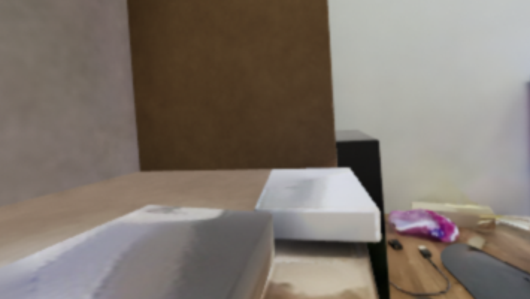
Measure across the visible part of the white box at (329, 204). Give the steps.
Real size ≈ 2.8 cm
Endpoints: (257, 204), (376, 204)
Apparent size = 376 - 257 = 119 px
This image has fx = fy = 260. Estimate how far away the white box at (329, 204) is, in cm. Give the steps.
Depth = focal length * real size / apparent size = 260 * 2.8 / 119 = 6.1 cm
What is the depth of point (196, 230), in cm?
4.9
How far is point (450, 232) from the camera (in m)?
0.53
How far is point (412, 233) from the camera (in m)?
0.56
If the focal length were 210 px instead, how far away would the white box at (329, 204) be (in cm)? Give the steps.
Depth = focal length * real size / apparent size = 210 * 2.8 / 119 = 4.9 cm
